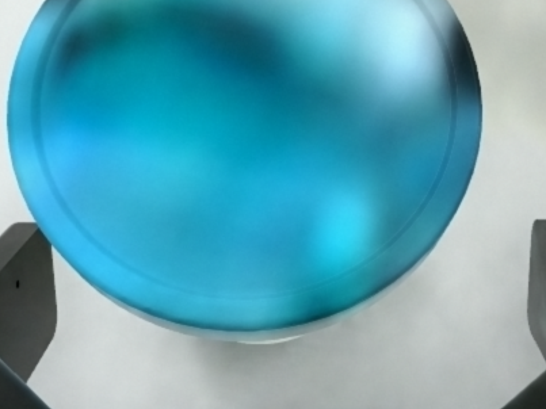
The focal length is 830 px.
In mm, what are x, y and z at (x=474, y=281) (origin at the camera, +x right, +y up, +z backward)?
(47, -18, -195)

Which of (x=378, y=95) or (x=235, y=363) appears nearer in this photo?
(x=378, y=95)

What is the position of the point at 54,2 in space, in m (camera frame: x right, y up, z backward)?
(-0.034, 0.032, -0.131)

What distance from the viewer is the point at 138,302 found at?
11.6cm

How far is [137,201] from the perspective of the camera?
0.398ft

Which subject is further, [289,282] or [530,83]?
[530,83]

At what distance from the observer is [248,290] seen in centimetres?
11.7

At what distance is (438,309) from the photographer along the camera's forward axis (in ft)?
0.632

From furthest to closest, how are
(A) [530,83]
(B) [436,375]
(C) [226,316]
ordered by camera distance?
(A) [530,83], (B) [436,375], (C) [226,316]

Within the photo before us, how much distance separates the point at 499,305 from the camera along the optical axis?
19.3 cm

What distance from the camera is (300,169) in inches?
4.82

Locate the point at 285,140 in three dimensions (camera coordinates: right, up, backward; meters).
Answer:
(0.002, 0.010, -0.124)

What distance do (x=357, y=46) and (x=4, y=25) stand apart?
0.124 meters

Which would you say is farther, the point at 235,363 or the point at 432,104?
the point at 235,363

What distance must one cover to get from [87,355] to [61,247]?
3.09 inches

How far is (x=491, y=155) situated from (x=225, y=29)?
0.321ft

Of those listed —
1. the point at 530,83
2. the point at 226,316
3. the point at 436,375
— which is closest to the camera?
the point at 226,316

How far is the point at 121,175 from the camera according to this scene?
0.123m

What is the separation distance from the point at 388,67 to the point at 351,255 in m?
0.031

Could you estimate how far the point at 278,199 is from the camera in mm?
121

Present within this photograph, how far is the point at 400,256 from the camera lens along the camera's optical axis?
11.7 cm

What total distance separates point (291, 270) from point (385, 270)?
1.3cm
